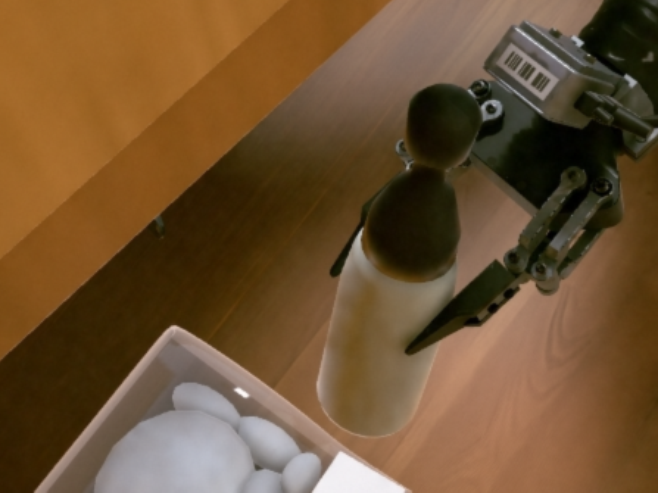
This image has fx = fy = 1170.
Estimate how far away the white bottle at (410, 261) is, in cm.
53.2
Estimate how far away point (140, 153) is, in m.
0.40
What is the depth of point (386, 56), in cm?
106.3
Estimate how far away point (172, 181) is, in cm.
42.9
